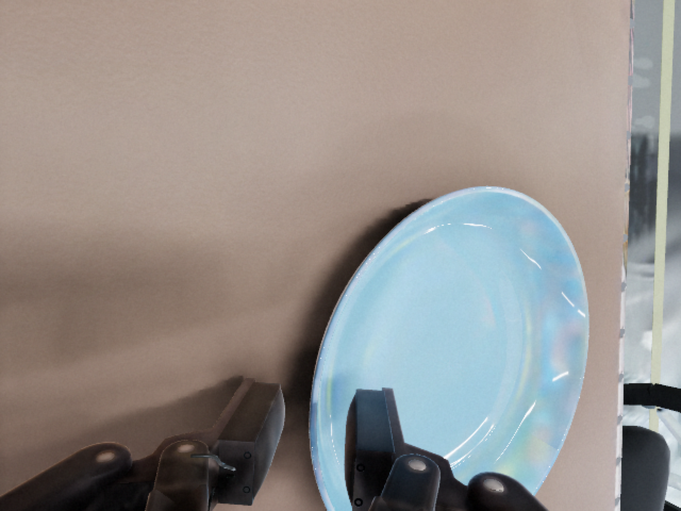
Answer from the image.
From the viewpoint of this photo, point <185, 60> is 15.5 cm away.
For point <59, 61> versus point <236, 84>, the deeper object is point <236, 84>.
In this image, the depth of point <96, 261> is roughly 14.7 cm.
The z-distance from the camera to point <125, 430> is 15.7 cm.
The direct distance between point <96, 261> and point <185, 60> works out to 8.0 cm.
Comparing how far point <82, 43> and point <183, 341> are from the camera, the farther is point <183, 341>.
